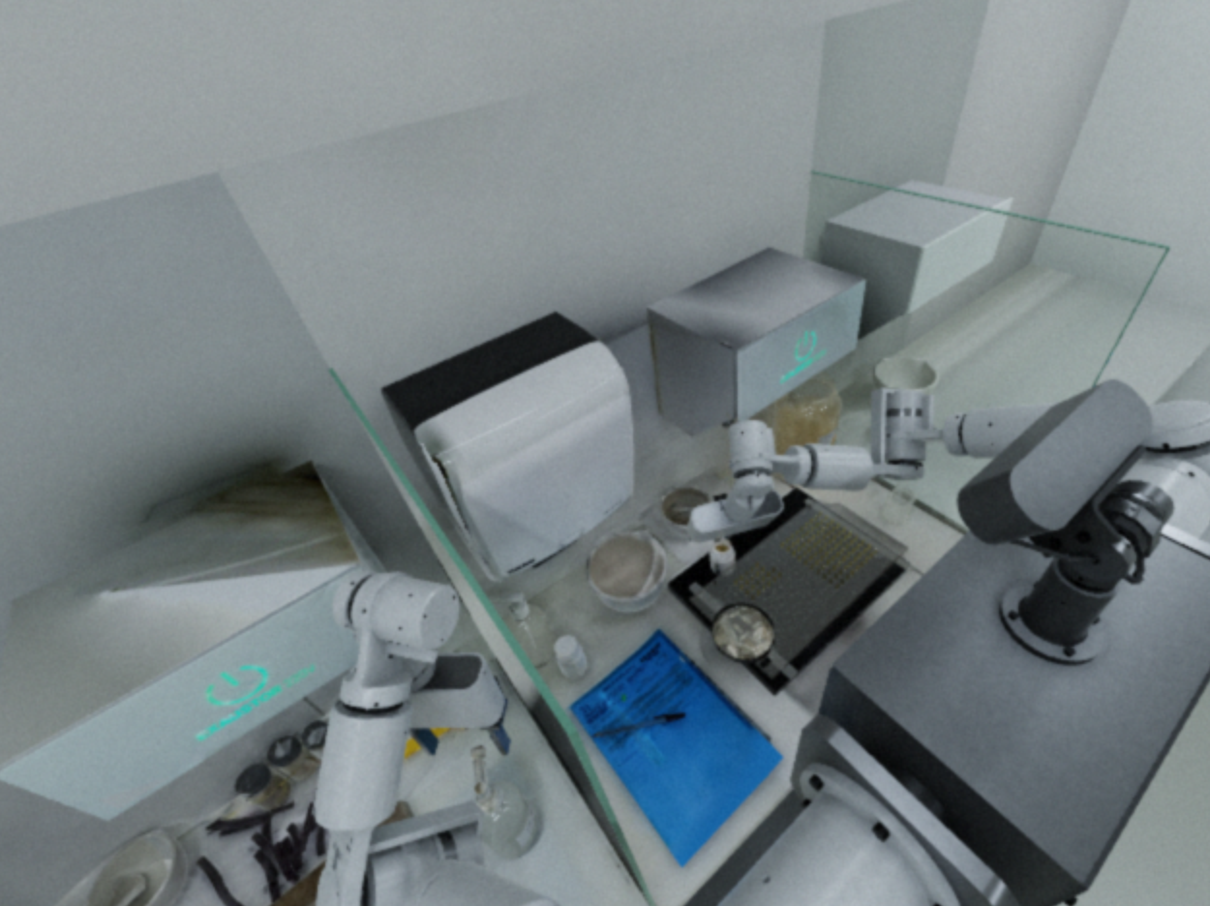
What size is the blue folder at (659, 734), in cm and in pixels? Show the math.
Actual span ≈ 30.7 cm
Edge pixels: (604, 677), (733, 812)
Apparent span = √((733 - 604)² + (812 - 677)²) = 187 px
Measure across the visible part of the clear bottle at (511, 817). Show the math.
Actual span ≈ 10.7 cm
Edge pixels: (500, 855), (520, 790)
Apparent span = √((520 - 500)² + (855 - 790)²) = 68 px
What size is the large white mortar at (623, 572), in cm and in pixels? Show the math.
Actual span ≈ 16.7 cm
Edge pixels: (592, 589), (665, 552)
Apparent span = √((665 - 592)² + (589 - 552)²) = 82 px
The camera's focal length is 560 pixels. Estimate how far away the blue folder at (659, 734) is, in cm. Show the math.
Depth = focal length · actual span / apparent span = 560 · 30.7 / 187 = 91.9 cm
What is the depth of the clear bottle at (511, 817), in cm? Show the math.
Depth = focal length · actual span / apparent span = 560 · 10.7 / 68 = 88.1 cm
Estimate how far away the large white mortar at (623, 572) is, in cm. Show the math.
Depth = focal length · actual span / apparent span = 560 · 16.7 / 82 = 114.0 cm
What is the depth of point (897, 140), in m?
1.22
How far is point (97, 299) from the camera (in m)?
0.55
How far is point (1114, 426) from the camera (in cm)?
36.1
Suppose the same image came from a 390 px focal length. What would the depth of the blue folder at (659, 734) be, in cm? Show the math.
Depth = focal length · actual span / apparent span = 390 · 30.7 / 187 = 64.0 cm
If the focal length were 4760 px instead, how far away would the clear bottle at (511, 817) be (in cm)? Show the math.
Depth = focal length · actual span / apparent span = 4760 · 10.7 / 68 = 749.0 cm
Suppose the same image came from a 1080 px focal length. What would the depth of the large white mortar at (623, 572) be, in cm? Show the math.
Depth = focal length · actual span / apparent span = 1080 · 16.7 / 82 = 220.0 cm
